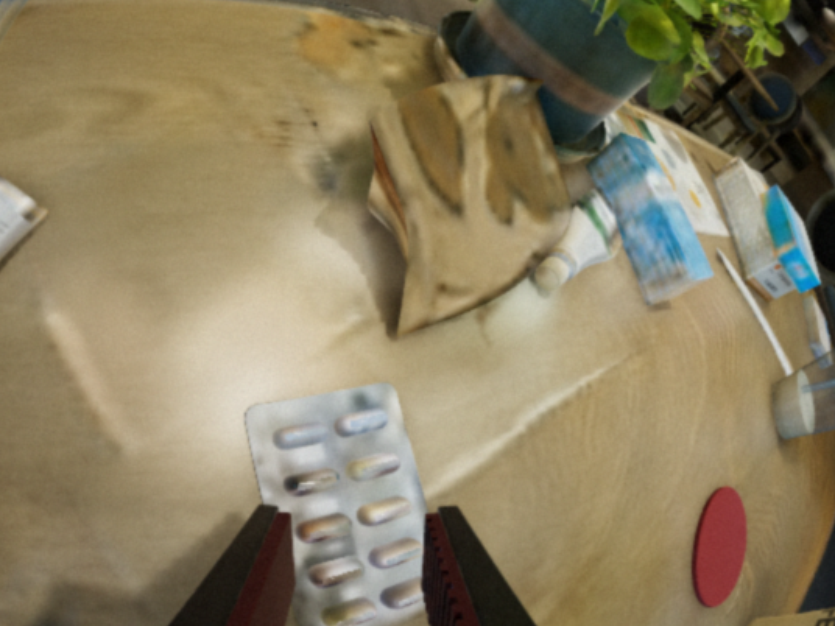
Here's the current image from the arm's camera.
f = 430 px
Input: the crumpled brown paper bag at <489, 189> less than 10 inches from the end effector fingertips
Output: Yes
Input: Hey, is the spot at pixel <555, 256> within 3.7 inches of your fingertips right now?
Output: No
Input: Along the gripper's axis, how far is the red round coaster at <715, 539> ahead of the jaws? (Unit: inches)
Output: Something like 4.2 inches.
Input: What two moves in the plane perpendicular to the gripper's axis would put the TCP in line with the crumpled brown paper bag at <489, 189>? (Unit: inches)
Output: Move 2.5 inches right and 4.5 inches up.
